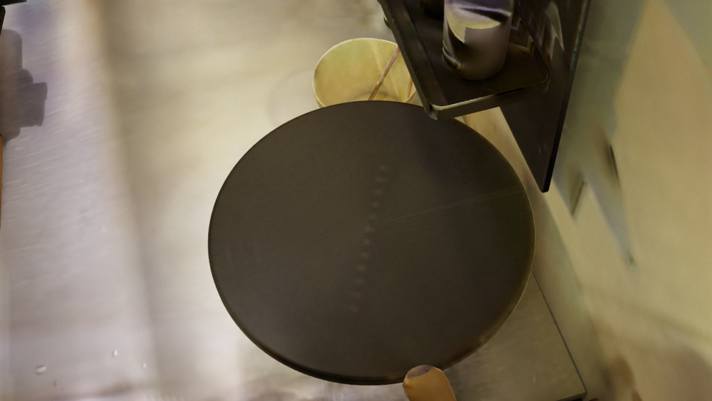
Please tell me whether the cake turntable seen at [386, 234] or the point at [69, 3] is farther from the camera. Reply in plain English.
Out of the cake turntable seen at [386, 234] and the point at [69, 3], the one further from the camera is the point at [69, 3].
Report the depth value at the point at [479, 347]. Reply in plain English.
The estimated depth of the point at [479, 347] from the camera is 0.700 m.
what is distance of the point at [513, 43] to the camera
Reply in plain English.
In this image, the depth of the point at [513, 43] is roughly 0.646 m.
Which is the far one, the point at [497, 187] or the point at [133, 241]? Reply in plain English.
Comparing the point at [133, 241] and the point at [497, 187], the more distant object is the point at [133, 241].
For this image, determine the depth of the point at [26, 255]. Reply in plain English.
The camera depth at the point at [26, 255] is 0.916 m.
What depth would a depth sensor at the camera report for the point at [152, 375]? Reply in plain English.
The distance from the camera to the point at [152, 375] is 0.832 m.
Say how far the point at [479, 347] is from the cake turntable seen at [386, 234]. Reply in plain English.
Straight-line distance, the point at [479, 347] to the cake turntable seen at [386, 234]: 0.132 m.
